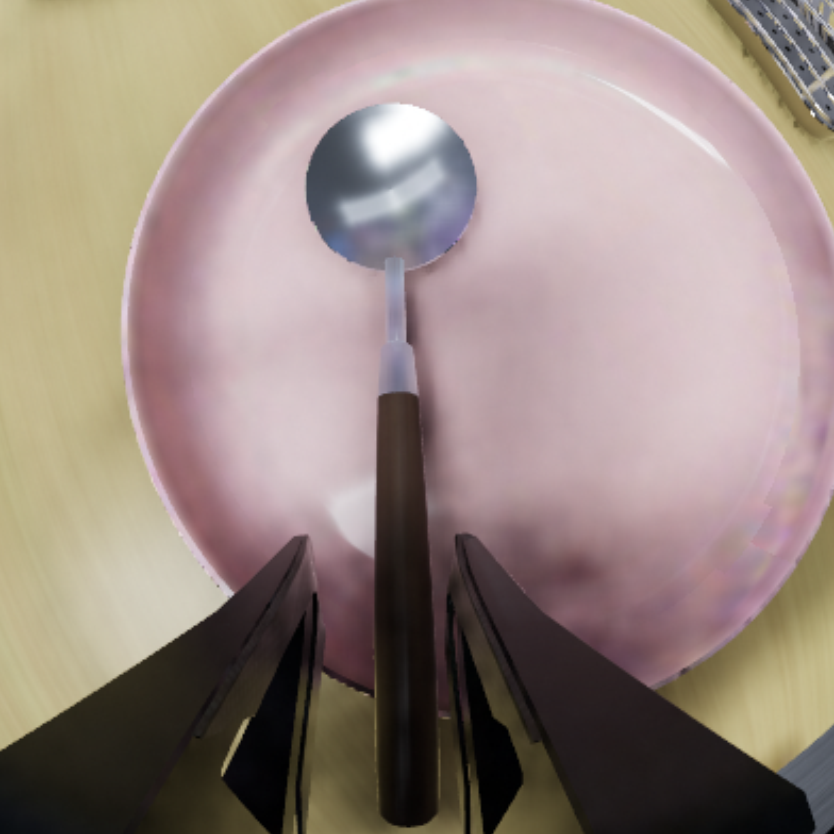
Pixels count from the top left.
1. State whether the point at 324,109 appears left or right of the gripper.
left
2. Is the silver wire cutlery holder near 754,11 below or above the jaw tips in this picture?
above
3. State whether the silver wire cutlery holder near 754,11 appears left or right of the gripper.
right
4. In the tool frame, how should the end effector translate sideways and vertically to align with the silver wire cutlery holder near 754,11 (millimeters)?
173 to the right / 179 up
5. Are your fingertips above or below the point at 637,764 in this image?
above
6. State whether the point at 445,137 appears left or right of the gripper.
right
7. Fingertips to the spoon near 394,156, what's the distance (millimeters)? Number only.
110
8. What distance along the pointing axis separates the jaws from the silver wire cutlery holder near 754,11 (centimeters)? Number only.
13.1
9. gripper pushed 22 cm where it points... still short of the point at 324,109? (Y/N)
N
